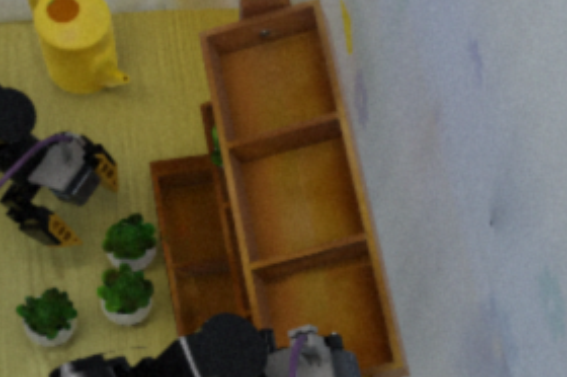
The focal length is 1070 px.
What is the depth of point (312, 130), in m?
1.042
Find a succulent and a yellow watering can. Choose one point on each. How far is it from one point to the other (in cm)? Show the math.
Succulent: at (49, 317), depth ≈ 125.6 cm
Yellow watering can: at (61, 31), depth ≈ 131.9 cm
Gap in the image plane ≈ 34.9 cm
Depth gap = 131.9 - 125.6 = 6.3 cm
Straight-line distance = √(gap in the image plane² + depth gap²) = √(34.9² + 6.3²) = 35.5 cm
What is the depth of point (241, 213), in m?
1.025
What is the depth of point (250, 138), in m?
1.037
